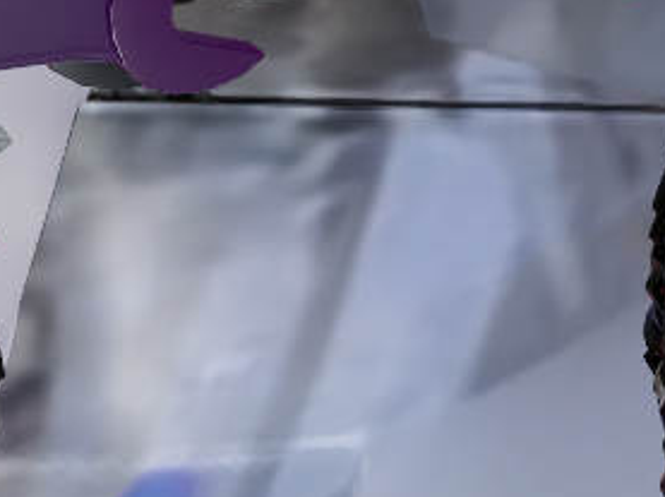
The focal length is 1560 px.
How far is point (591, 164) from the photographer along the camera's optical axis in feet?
0.800

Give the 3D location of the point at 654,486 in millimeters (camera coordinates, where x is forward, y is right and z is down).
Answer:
(292, 60, 44)

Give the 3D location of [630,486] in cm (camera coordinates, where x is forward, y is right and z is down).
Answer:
(28.7, 5.4, 4.3)

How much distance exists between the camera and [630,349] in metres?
0.266

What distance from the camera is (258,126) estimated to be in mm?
211

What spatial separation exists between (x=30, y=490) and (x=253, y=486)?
34 mm

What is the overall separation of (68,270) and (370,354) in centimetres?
5.1

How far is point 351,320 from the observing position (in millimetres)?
231

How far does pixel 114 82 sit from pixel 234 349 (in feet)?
0.159

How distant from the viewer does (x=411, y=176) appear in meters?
0.226

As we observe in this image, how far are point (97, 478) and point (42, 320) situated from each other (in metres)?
0.028

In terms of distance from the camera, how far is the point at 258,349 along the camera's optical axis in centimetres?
22.5

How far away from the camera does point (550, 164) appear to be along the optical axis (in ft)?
0.786

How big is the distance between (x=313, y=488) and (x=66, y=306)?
5.6cm

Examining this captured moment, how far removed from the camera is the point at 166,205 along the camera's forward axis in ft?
0.682

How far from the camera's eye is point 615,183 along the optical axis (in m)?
0.247

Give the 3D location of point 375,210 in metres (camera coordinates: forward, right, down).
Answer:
(0.224, 0.006, -0.006)
